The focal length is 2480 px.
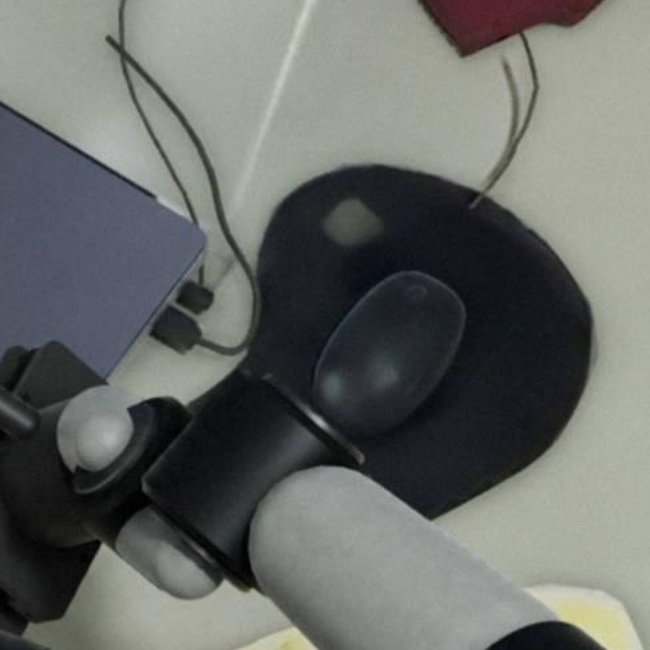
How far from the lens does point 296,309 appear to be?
1.258 m

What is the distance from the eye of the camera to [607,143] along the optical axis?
1.311m

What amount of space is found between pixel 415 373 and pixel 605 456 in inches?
4.07

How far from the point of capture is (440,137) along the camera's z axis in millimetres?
1312

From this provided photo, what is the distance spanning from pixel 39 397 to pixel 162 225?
9.77 inches

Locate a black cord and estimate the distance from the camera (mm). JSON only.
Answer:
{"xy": [213, 182], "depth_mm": 1286}

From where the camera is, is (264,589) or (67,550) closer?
(264,589)

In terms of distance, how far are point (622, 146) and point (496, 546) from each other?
0.785 feet

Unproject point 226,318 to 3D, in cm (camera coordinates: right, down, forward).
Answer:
(-5.0, -0.3, 126.0)

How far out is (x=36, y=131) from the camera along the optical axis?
1271 millimetres

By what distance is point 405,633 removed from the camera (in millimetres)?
765

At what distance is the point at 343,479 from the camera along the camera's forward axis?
0.829 m

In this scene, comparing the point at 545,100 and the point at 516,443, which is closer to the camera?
the point at 516,443

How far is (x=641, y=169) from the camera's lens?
130.4 cm

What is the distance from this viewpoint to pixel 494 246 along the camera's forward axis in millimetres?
1266

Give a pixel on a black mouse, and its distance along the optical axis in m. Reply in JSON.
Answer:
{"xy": [367, 396], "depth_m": 1.209}

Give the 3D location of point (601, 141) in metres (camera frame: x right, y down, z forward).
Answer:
(0.146, -0.097, 1.312)

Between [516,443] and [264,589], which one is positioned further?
[516,443]

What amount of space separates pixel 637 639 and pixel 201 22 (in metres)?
0.418
